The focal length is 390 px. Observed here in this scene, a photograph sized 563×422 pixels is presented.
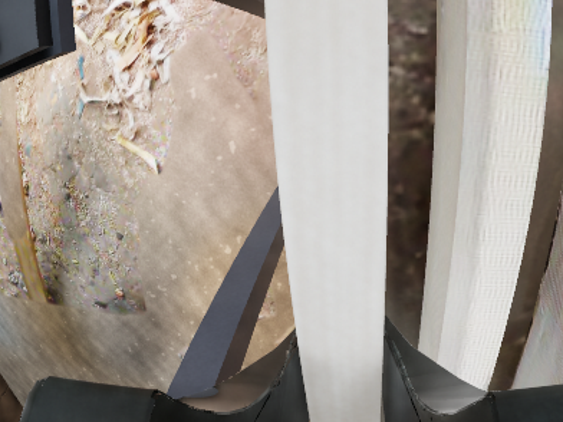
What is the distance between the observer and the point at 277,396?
82 millimetres

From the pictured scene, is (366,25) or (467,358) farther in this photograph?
(467,358)

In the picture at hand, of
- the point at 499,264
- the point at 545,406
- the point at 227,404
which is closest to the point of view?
the point at 545,406

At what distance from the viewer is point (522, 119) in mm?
96

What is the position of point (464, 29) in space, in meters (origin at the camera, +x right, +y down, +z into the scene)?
(0.048, -0.053, 0.093)

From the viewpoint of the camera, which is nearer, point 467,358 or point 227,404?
point 227,404

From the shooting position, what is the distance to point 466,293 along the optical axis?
0.12 meters

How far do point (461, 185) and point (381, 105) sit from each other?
0.05 m

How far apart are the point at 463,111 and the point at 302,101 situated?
0.05 metres

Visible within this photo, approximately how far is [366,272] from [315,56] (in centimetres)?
5.1

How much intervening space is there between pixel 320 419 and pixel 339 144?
9.0 cm

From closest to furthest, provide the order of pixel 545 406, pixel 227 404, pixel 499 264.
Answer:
pixel 545 406 < pixel 227 404 < pixel 499 264

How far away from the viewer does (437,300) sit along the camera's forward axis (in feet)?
0.46

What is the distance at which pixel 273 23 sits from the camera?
0.240 ft

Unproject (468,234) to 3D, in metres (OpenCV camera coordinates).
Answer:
(0.059, 0.006, 0.113)

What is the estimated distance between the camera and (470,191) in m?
0.11

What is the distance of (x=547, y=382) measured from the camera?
0.459 feet

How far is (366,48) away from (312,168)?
0.03 meters

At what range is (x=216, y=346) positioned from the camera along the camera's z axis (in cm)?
44.0

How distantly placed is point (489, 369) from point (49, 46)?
247mm

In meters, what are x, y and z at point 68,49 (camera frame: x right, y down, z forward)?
(-0.107, -0.082, 0.166)

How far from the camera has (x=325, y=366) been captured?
10.6cm

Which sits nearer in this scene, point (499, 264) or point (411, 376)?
point (411, 376)
